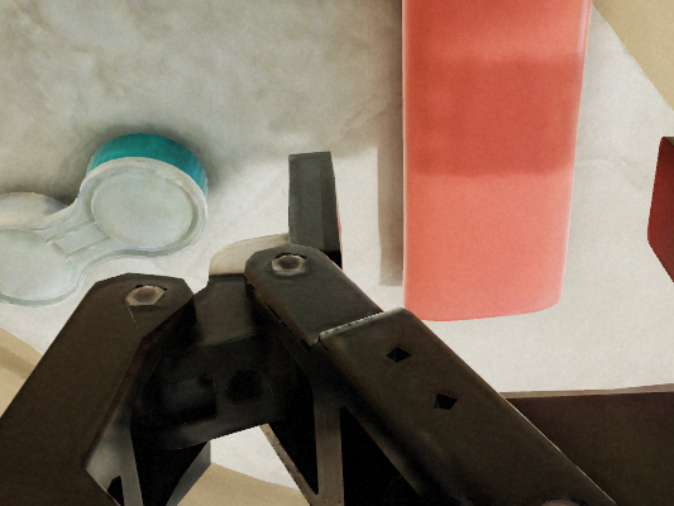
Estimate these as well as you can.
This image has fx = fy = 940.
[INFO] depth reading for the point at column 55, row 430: 10 cm
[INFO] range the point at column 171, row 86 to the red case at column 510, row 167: 8 cm
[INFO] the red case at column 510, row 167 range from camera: 21 cm
